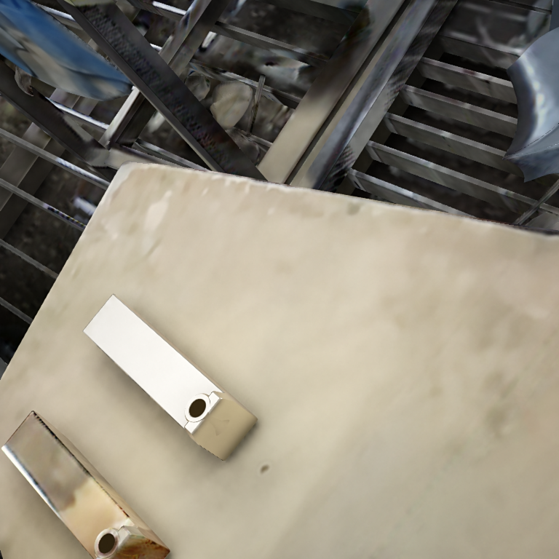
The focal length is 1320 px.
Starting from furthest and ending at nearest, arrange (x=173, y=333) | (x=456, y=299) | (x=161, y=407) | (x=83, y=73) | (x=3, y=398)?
(x=83, y=73), (x=3, y=398), (x=173, y=333), (x=161, y=407), (x=456, y=299)

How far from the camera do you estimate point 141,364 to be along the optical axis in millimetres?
684

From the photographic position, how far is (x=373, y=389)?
62.2 centimetres

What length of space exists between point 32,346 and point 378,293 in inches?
8.95

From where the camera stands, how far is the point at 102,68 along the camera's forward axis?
1.054 m

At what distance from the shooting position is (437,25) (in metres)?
1.235

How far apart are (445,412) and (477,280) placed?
0.067 meters

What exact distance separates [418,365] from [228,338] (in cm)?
11.6

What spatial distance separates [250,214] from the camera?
0.721 meters

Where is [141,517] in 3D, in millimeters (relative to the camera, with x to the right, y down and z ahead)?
(-69, 119, 661)

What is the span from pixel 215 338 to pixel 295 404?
7.1 centimetres

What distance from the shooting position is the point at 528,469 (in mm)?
560

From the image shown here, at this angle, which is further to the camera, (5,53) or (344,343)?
(5,53)

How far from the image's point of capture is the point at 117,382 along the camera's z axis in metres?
0.714

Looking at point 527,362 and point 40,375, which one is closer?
point 527,362

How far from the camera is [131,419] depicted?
696 mm

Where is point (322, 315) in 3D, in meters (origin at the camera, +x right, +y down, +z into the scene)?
(0.021, 0.018, 0.660)
